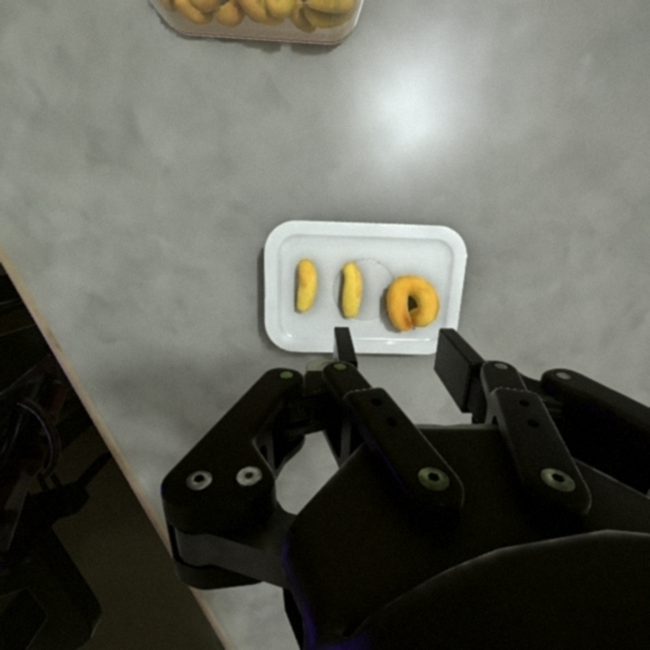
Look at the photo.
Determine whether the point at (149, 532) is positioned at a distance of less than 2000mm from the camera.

Yes

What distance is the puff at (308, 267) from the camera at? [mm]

Around 272mm

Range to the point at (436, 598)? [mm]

Around 40mm

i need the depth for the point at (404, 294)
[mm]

Around 274mm

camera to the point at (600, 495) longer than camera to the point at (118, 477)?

No

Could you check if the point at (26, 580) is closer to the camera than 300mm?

No

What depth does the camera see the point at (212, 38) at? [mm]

Around 271mm

